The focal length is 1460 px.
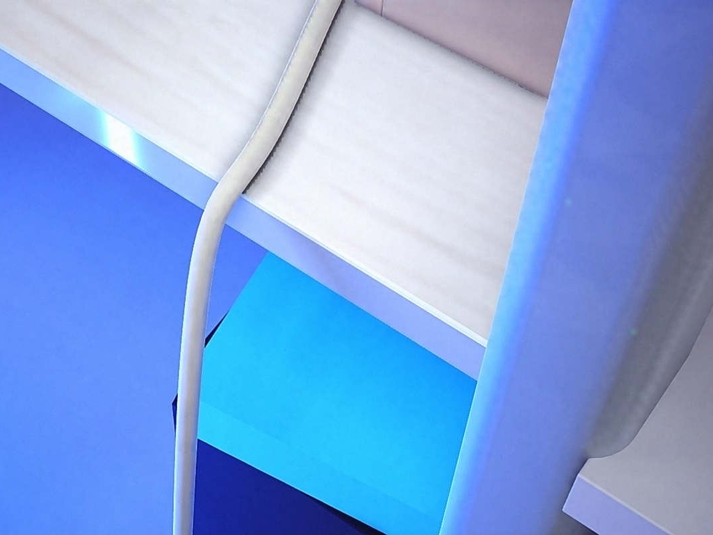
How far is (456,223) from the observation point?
1.528 feet

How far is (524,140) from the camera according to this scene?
485 mm

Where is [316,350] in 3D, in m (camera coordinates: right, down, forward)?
(-0.020, 0.041, 0.732)

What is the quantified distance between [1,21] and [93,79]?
0.042 metres

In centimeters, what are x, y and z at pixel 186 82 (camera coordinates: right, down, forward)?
(-5.7, -6.2, 49.2)

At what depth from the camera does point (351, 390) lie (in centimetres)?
72.1

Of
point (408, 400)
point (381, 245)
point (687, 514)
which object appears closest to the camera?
point (687, 514)

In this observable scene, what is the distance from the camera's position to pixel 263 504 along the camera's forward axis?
30.71 inches

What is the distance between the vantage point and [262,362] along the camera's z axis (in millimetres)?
726

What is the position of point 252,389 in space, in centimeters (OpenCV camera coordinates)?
(-5.1, 6.0, 71.8)

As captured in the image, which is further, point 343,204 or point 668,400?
point 343,204

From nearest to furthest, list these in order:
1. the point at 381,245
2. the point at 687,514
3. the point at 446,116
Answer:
the point at 687,514 → the point at 381,245 → the point at 446,116

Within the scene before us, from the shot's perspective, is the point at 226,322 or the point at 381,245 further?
the point at 226,322

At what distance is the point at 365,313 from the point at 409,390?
49 millimetres

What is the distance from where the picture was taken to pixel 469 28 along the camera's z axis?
490mm

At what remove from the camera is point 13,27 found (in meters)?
0.501

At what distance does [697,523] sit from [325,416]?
32.0 centimetres

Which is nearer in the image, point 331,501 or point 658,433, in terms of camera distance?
point 658,433

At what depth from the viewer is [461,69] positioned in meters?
0.501

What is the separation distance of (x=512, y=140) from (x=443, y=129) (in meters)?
0.023

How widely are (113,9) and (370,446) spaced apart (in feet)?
0.916

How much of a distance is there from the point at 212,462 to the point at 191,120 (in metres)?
0.336

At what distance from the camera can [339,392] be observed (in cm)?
72.0
